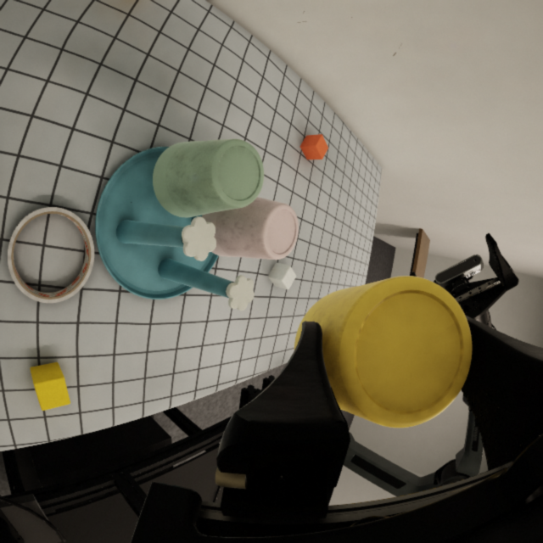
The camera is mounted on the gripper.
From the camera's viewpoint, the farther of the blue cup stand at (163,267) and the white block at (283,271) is the white block.
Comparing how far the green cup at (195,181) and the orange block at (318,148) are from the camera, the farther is the orange block.
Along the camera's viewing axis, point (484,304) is 11.4 inches out.
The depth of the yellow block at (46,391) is 7.7 inches.
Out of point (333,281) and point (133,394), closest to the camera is point (133,394).
